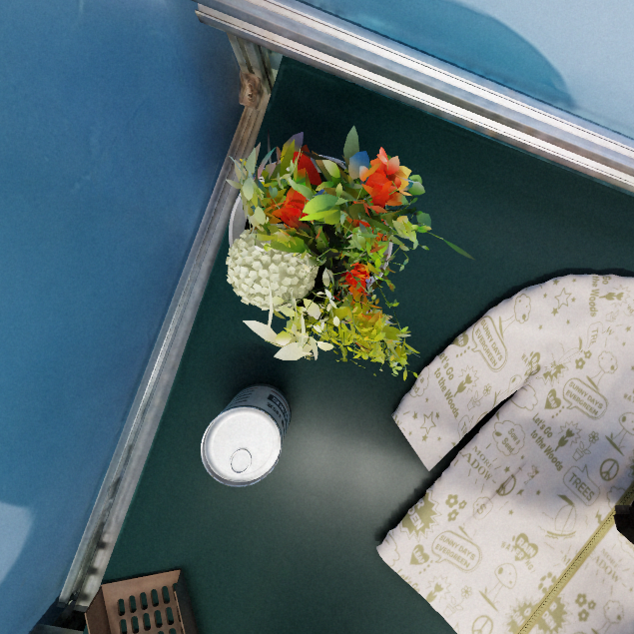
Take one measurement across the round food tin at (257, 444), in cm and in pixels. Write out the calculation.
True size ≈ 7.3 cm
Opposite edges: (222, 411), (277, 463)
Size in pixels = √((277 − 222)² + (463 − 411)²) = 76 px
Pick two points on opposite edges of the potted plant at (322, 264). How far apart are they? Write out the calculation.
True size ≈ 11.0 cm
Opposite edges: (313, 356), (333, 157)
Size in pixels = √((333 − 313)² + (356 − 157)²) = 200 px
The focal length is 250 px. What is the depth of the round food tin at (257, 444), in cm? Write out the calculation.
Depth = focal length × true size / size in pixels = 250 × 7.3 / 76 = 24.0 cm
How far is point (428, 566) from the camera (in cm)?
29.7
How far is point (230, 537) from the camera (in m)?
0.289
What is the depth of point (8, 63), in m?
0.138
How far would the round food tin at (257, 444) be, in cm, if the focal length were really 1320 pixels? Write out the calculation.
Depth = focal length × true size / size in pixels = 1320 × 7.3 / 76 = 126.8 cm
